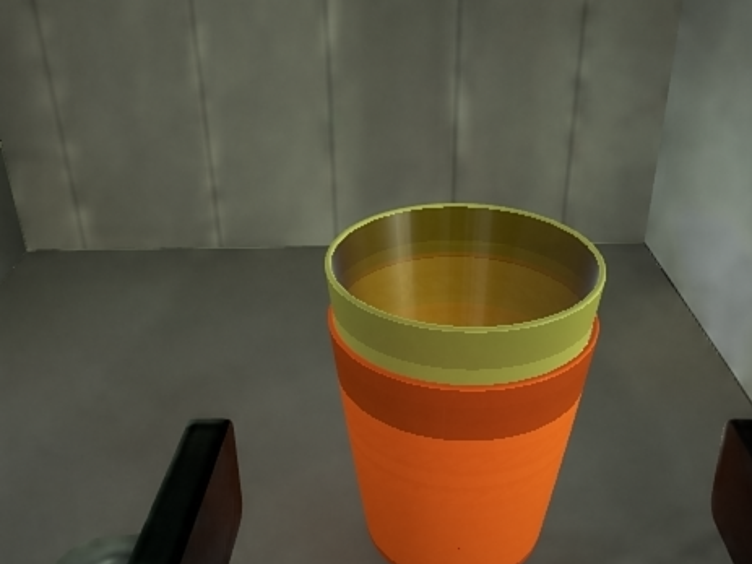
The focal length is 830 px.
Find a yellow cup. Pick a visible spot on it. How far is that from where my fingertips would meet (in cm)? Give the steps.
Where the fingertips would meet: at (472, 421), depth ≈ 15.9 cm
Yellow cup: at (543, 277), depth ≈ 25.7 cm
Forward = object depth - fingertip depth = 25.7 - 15.9 = 9.8 cm
Right of the fingertips ≈ 2.9 cm
Down from the fingertips ≈ -3.2 cm
Total distance = √(forward² + right² + down²) = √(9.8² + 2.9² + (-3.2)²) = 10.7 cm
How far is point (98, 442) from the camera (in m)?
0.317
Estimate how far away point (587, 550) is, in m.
0.273
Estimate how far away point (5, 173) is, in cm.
43.4
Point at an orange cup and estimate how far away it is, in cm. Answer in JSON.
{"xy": [424, 459], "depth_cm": 22.1}
